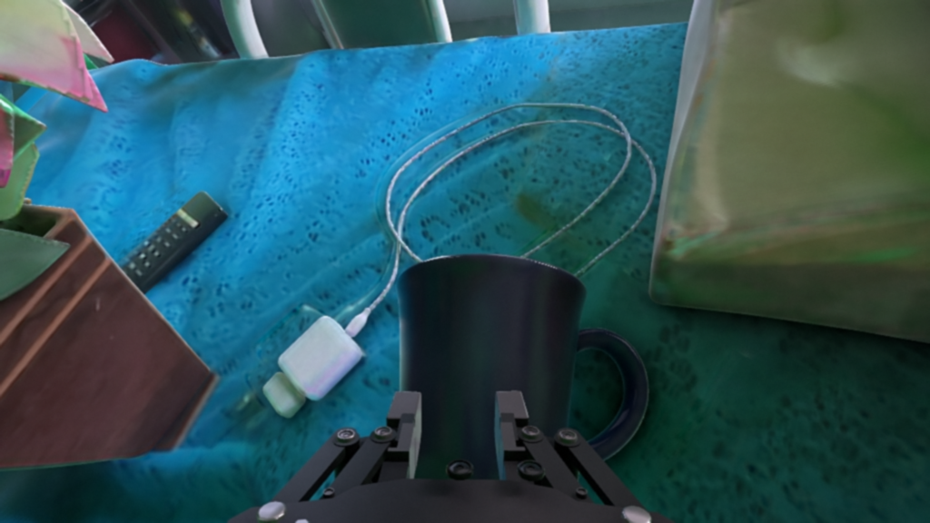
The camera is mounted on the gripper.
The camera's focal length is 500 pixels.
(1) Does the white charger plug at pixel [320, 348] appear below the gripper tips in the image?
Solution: No.
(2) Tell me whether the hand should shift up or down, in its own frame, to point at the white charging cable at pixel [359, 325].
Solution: The gripper should go down.
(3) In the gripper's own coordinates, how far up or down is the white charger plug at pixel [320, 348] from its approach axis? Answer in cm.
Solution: Go 3.3 centimeters down.
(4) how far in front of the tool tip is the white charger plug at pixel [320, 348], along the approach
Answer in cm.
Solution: Roughly 13.5 centimeters ahead of the tips.
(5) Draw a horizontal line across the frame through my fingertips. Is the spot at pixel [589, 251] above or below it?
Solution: The spot at pixel [589, 251] appears above the fingertips in the frame.
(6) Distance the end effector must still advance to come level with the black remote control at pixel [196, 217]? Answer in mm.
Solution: Roughly 268 millimeters ahead of the tips.
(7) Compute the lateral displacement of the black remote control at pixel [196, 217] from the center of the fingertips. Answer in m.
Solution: Estimate: 0.225 meters left.
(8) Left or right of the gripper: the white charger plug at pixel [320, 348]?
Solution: Pretty sure it's left.
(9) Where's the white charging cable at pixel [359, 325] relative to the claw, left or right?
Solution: Going by the photo, left.
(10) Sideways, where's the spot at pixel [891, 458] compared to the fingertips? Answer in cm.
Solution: Probably 18.7 centimeters right.
